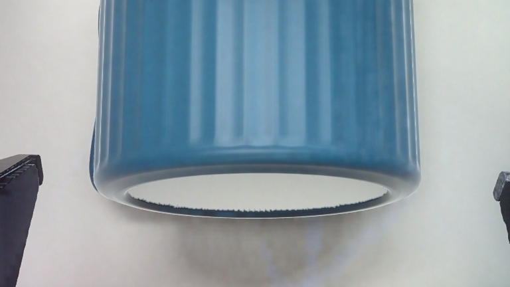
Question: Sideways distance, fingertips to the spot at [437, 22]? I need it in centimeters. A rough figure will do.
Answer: For the spot at [437, 22]: 6 centimeters right.

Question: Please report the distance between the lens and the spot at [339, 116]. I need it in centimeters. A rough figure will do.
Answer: I'd say 11 centimeters.

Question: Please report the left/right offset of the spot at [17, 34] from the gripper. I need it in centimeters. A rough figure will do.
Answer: Best guess: 9 centimeters left.

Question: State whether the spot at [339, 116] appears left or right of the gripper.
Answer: Looks like right.

